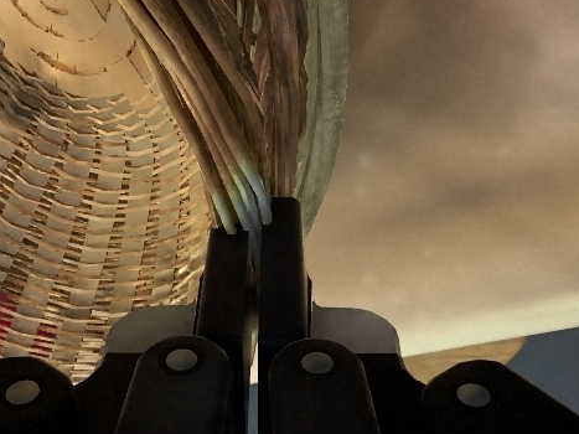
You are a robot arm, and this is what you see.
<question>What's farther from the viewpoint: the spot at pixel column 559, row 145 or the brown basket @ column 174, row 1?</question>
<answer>When the spot at pixel column 559, row 145 and the brown basket @ column 174, row 1 are compared by camera distance, the farther is the spot at pixel column 559, row 145.</answer>
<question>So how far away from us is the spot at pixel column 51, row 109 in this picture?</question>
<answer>In camera coordinates, the spot at pixel column 51, row 109 has a depth of 23.7 cm.</answer>
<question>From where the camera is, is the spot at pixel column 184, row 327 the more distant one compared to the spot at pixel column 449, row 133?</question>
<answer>No</answer>
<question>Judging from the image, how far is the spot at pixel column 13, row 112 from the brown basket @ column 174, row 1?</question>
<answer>The distance separating the spot at pixel column 13, row 112 and the brown basket @ column 174, row 1 is roughly 14.9 cm.</answer>
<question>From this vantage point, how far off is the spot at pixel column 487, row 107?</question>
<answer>Relative to the camera, the spot at pixel column 487, row 107 sits at a depth of 24.4 cm.</answer>
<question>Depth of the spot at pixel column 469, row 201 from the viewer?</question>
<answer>The depth of the spot at pixel column 469, row 201 is 27.2 cm.</answer>
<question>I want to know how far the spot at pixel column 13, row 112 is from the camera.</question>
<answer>The range from the camera to the spot at pixel column 13, row 112 is 24.0 cm.</answer>
